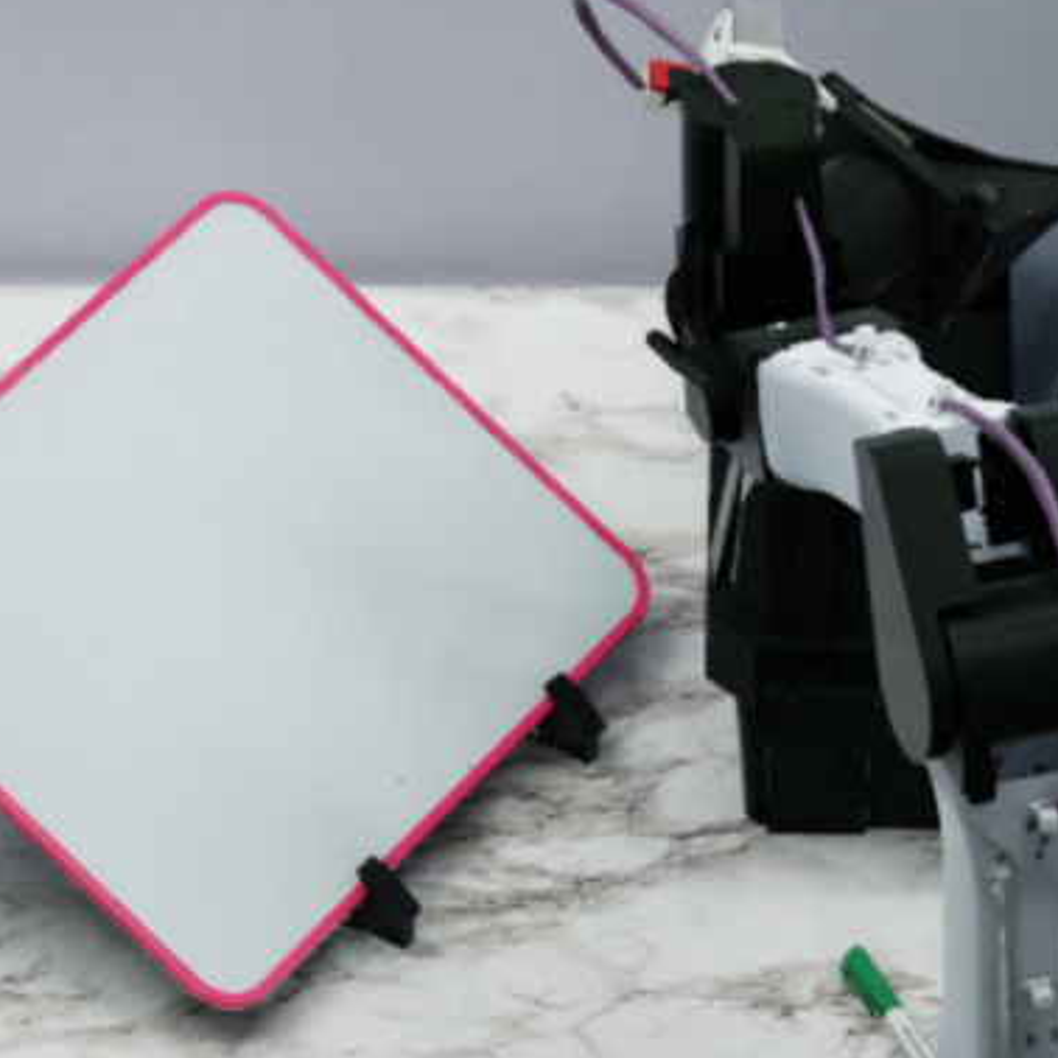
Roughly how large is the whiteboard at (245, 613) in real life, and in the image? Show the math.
Real size ≈ 28.1 cm
Endpoints: (4, 375), (447, 813)
Size in pixels = √((447 − 4)² + (813 − 375)²) = 623 px
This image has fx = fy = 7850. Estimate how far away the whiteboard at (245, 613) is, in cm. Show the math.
Depth = focal length × real size / size in pixels = 7850 × 28.1 / 623 = 354.1 cm
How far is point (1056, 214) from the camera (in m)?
3.372
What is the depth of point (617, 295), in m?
3.842
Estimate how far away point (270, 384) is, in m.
3.596
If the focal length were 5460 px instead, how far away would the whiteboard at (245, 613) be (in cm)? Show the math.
Depth = focal length × real size / size in pixels = 5460 × 28.1 / 623 = 246.3 cm
